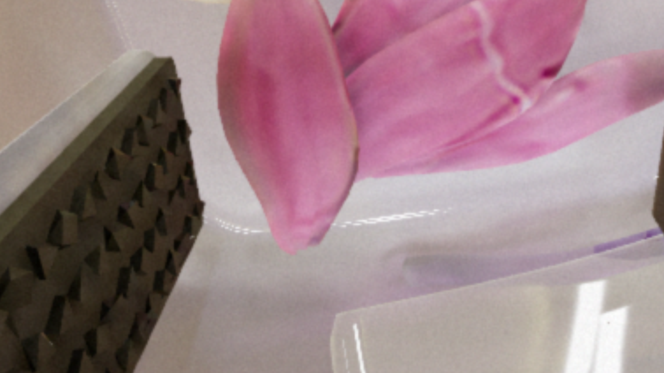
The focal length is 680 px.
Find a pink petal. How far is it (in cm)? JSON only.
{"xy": [276, 55], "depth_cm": 9.3}
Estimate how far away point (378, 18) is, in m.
0.104
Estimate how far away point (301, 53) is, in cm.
9.4
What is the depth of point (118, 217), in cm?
6.8
